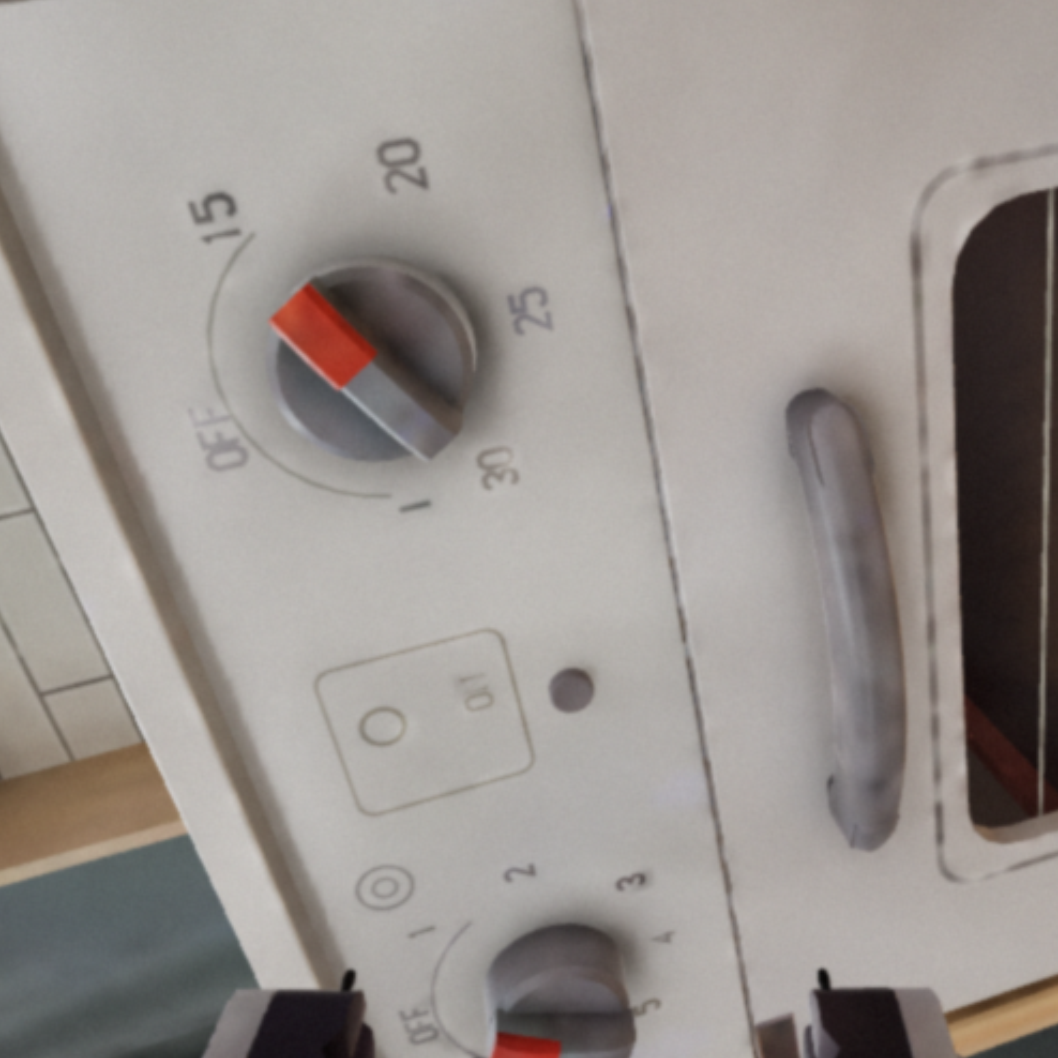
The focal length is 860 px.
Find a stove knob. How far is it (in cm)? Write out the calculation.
Position in the image: (388, 390)
Endpoints: (266, 358), (475, 358)
Size in the image = 475 - 266 = 209 px
Real size ≈ 3.8 cm
Depth = focal length × real size / size in the image = 860 × 3.8 / 209 = 15.6 cm
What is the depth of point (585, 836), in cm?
22.8
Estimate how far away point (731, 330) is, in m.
0.187
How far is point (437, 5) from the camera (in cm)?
15.7
